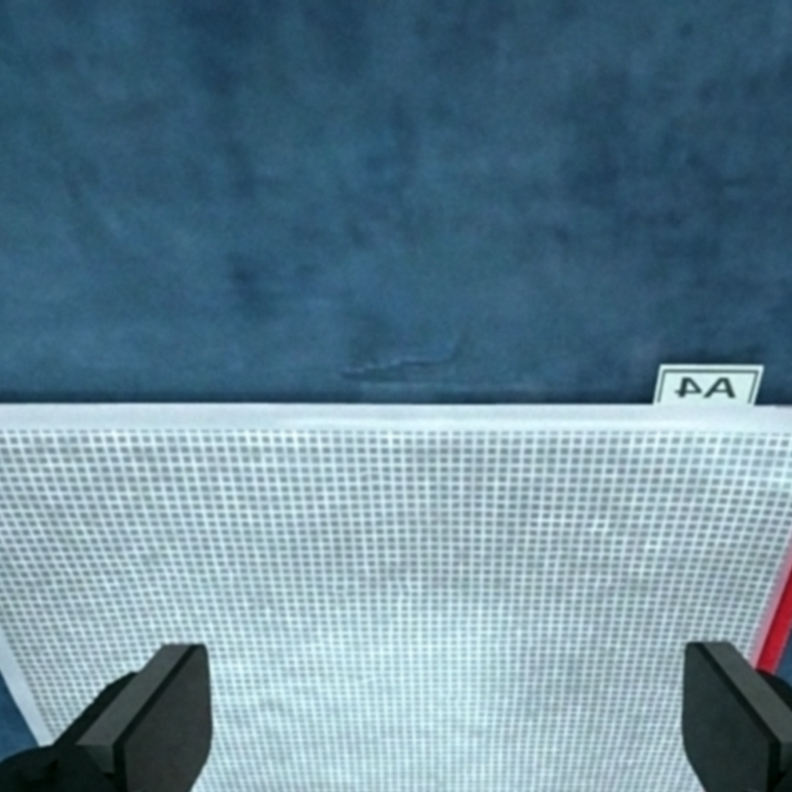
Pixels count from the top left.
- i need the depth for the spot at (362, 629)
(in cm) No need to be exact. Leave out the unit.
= 25
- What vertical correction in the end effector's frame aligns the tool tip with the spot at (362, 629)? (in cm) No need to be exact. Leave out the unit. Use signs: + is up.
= -3
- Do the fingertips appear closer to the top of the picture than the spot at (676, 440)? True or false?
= false
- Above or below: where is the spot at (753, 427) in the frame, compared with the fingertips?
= above
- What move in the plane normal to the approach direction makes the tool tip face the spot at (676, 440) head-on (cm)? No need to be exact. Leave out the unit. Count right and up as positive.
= [6, 4]
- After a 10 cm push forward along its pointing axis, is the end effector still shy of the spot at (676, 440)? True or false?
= false
